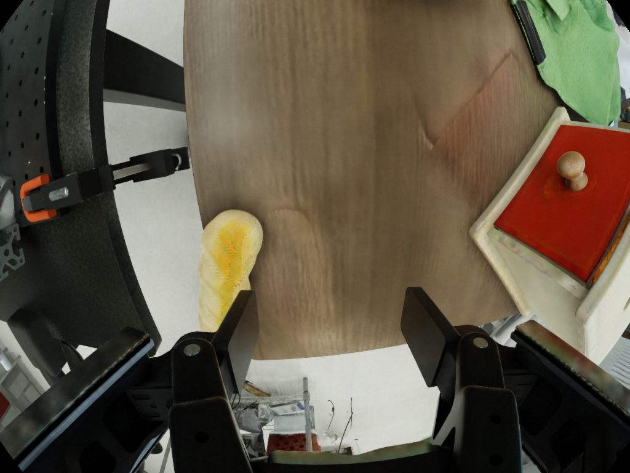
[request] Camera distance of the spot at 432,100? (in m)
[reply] 0.130 m
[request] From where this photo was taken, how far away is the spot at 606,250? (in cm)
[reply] 7.0 cm
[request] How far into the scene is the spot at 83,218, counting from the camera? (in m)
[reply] 0.135 m
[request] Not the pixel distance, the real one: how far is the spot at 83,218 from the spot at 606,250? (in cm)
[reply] 32.2 cm
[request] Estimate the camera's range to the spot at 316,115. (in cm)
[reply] 13.1 cm
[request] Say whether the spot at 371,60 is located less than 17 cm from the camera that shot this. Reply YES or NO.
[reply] YES
